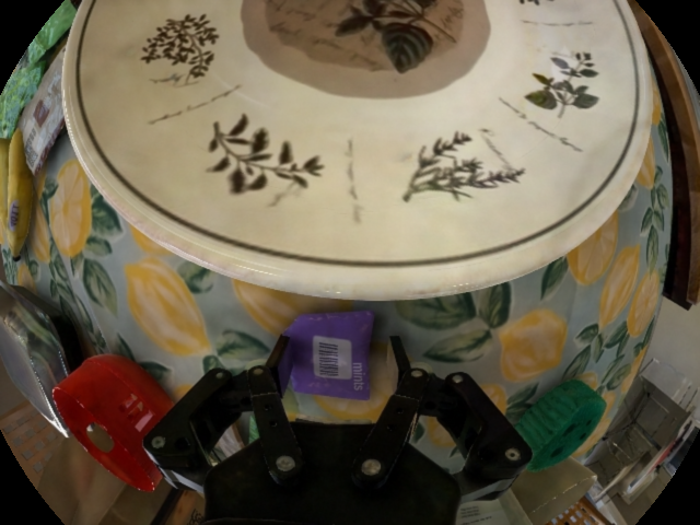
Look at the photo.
(1) Please work out how wide the small purple packet at (335, 360) is. Answer in cm.
Solution: 5 centimeters
(2) Compute the depth of the red hollow cylinder at (96, 393) in camera coordinates. Answer in cm.
Solution: 11 centimeters
